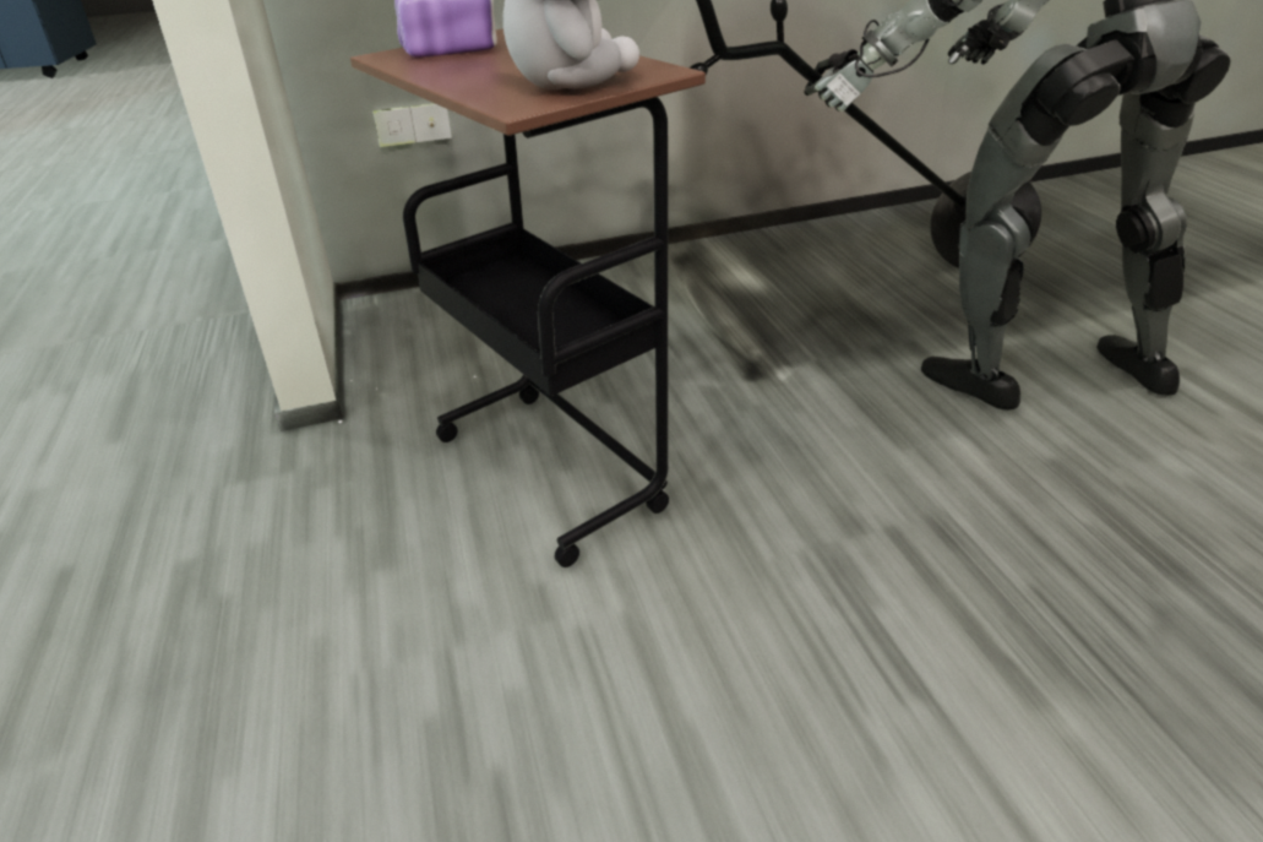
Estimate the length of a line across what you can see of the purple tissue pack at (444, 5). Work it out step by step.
True span ≈ 13.5 cm
Edges: (395, 11), (493, 0)
Span in the image = sqrt((493 - 395)^2 + (11 - 0)^2) = 99 px
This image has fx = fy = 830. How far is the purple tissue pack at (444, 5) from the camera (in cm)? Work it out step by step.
Depth = focal length * true span / span in the image = 830 * 13.5 / 99 = 113.2 cm
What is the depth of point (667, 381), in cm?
130.1
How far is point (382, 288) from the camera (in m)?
2.159
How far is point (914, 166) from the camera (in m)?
1.813
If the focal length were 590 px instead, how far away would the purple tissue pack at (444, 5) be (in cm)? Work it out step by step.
Depth = focal length * true span / span in the image = 590 * 13.5 / 99 = 80.5 cm
